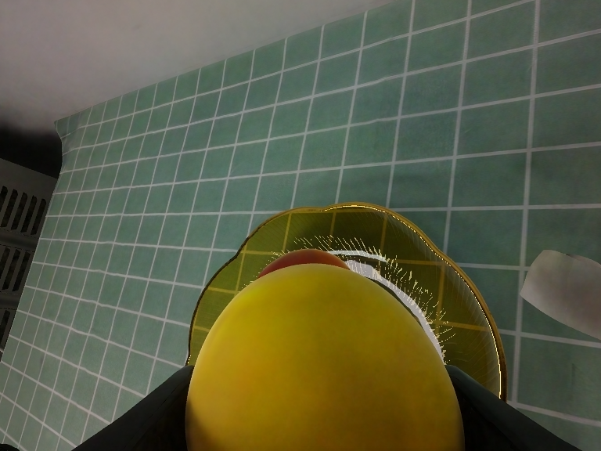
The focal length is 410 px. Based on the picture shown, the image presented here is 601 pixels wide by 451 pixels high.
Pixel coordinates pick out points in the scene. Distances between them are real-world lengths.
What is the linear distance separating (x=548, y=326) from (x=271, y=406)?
219 millimetres

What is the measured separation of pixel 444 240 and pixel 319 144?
0.486 feet

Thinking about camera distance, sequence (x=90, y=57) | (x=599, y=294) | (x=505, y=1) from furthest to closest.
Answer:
(x=90, y=57) > (x=505, y=1) > (x=599, y=294)

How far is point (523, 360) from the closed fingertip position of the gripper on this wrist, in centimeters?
17.5

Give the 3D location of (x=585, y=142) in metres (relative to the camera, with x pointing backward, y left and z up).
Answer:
(-0.249, -0.171, 0.050)

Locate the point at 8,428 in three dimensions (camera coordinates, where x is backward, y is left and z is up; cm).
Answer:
(-56.4, 39.8, -27.6)

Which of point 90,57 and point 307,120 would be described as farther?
point 90,57

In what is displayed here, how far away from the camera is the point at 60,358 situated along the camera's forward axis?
533mm

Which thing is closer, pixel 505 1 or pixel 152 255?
pixel 505 1

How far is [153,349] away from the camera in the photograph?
43.1cm

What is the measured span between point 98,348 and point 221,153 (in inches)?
10.76

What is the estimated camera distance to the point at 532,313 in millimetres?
240

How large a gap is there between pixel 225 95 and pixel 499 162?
32.2 cm

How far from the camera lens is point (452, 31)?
0.326m

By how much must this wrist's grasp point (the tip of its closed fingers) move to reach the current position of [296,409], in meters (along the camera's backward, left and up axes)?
(0.043, 0.006, 0.013)

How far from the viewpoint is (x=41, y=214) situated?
2.871ft

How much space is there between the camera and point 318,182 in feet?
1.192

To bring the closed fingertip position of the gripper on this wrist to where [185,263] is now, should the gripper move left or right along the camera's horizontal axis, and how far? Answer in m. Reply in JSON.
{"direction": "left", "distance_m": 0.128}

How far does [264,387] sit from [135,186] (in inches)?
20.55

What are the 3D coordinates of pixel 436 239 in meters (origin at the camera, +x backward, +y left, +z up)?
(-0.286, -0.094, -0.010)

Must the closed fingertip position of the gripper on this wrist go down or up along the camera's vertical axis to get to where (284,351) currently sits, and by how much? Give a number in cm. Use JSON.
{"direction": "up", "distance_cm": 2.1}

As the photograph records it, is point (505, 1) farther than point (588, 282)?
Yes

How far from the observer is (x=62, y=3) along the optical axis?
0.456 metres

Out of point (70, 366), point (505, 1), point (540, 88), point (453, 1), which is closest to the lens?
point (540, 88)

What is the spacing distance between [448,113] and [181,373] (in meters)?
0.275

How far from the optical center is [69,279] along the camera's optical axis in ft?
1.906

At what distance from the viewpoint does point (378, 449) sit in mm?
69
